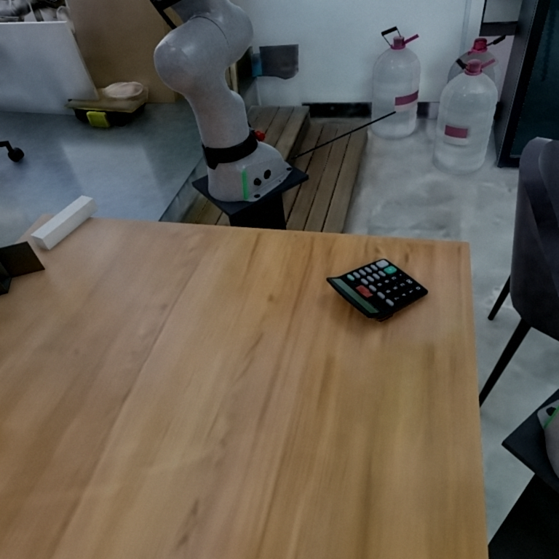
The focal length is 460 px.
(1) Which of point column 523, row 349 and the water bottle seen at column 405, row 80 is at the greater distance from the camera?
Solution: Looks like the water bottle seen at column 405, row 80.
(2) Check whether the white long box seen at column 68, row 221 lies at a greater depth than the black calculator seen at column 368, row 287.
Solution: Yes
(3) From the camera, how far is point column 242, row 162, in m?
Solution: Its depth is about 1.05 m.
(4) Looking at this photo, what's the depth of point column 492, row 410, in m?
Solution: Depth: 1.47 m.
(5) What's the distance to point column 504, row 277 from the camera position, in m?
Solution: Close to 1.86 m.
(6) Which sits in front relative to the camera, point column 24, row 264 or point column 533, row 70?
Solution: Point column 24, row 264 is closer.
